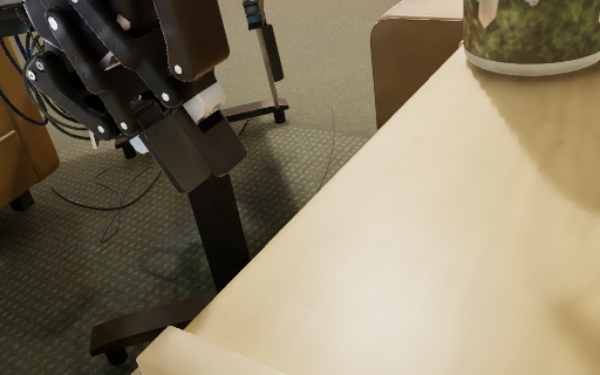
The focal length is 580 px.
How far away does the surface at (x=50, y=72) sit from the point where this was shot?
(a) 67 mm
(b) 297 mm
(c) 141 mm
(d) 628 mm
b
How far away does the surface at (x=454, y=31) sit from the point where this was shot?
(a) 313 mm
(b) 566 mm
b
How far away does the surface at (x=213, y=111) sit from the point where this was shot?
(a) 190 mm
(b) 404 mm
(c) 277 mm
(d) 130 mm
c
How far away does the surface at (x=140, y=216) sit from the point where this was shot?
(a) 1692 mm
(b) 791 mm
(c) 7743 mm
(d) 3620 mm
a
How far away does the surface at (x=401, y=74) sit from the point where this was shot?
(a) 307 mm
(b) 622 mm
b
